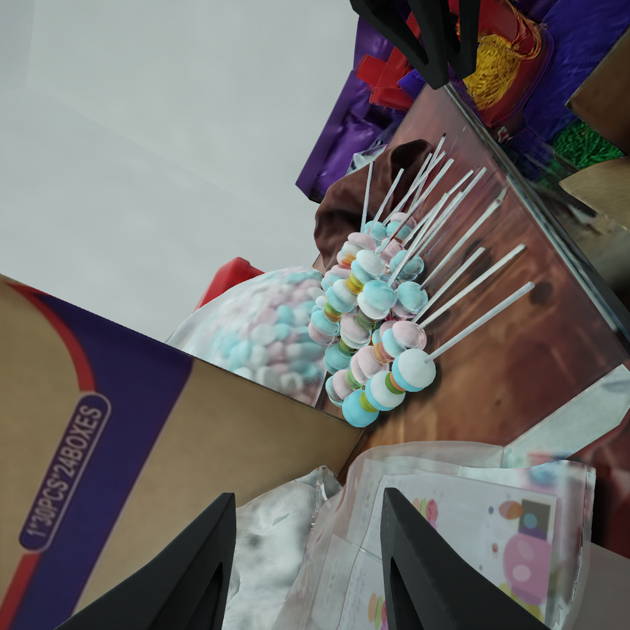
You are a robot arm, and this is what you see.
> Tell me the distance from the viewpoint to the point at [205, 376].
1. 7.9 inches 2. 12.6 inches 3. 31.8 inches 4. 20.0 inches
2
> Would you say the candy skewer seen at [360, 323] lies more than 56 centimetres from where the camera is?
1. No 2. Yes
1
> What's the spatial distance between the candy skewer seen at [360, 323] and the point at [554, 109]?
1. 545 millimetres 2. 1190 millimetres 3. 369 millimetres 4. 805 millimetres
2
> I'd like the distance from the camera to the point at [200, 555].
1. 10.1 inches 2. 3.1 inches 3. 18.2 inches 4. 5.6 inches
2
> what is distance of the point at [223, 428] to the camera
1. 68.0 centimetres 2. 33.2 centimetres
2
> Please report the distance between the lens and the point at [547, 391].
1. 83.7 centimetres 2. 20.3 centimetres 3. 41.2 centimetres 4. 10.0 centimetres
2
